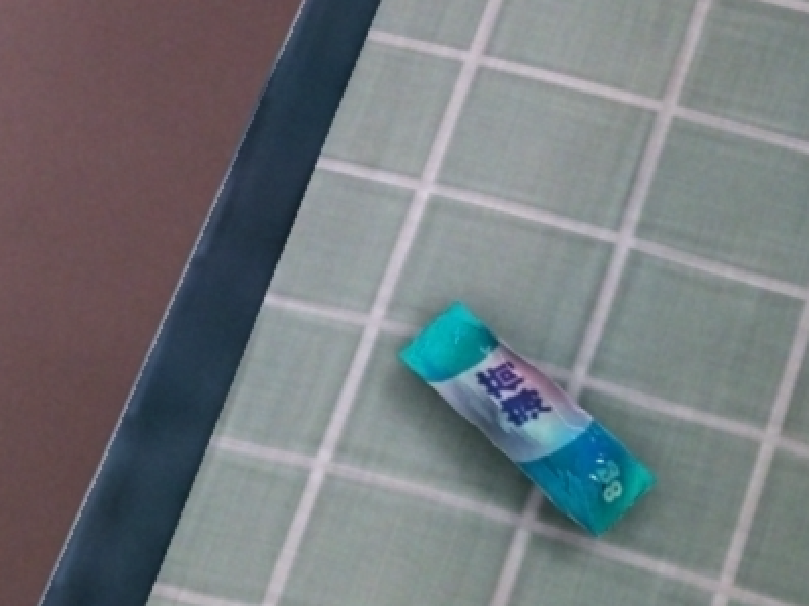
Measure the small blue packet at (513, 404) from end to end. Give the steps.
Real size ≈ 6.4 cm
Opposite edges: (430, 325), (625, 510)
Size in the image = sqrt((625 - 430)^2 + (510 - 325)^2) = 269 px
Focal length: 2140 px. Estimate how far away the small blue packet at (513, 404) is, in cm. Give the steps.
Depth = focal length * real size / size in the image = 2140 * 6.4 / 269 = 50.9 cm
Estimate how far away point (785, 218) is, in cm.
52.8
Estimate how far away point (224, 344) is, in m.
0.531
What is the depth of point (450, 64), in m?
0.554
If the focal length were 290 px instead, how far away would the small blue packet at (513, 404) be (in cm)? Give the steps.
Depth = focal length * real size / size in the image = 290 * 6.4 / 269 = 6.9 cm
